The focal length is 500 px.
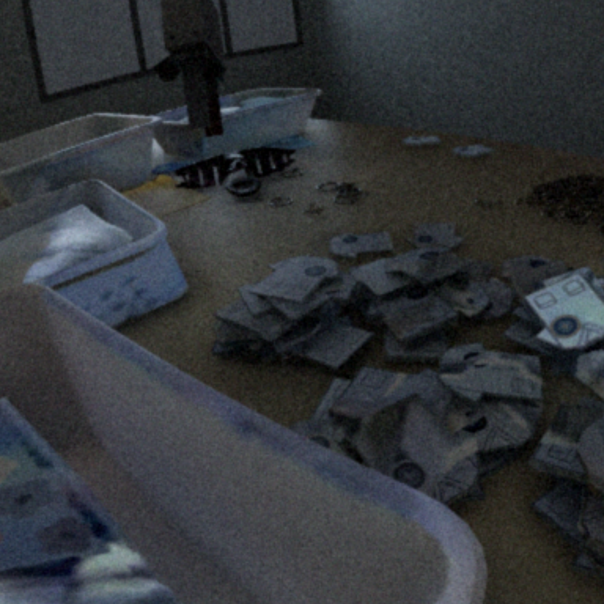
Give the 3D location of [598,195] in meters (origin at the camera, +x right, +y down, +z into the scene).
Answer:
(0.276, -0.092, 0.397)

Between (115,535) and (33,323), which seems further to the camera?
(33,323)

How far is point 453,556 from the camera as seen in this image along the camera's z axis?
0.089 metres

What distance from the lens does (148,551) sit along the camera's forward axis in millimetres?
174

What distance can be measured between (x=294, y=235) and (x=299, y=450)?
317 mm

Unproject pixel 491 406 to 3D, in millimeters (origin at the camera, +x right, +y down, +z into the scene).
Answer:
(83, 47, 205)

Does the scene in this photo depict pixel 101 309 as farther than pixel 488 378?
Yes

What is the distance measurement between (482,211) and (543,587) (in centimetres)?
34.1

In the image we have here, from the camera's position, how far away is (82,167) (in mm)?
541

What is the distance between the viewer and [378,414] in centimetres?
20.0

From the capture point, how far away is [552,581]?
14.3cm

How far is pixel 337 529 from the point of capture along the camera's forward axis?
0.378 ft

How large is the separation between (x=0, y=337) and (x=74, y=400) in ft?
0.158

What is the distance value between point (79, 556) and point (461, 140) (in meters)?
0.659

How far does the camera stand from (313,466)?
116 mm

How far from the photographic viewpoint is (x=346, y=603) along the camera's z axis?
0.118 metres

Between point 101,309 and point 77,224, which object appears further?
point 77,224
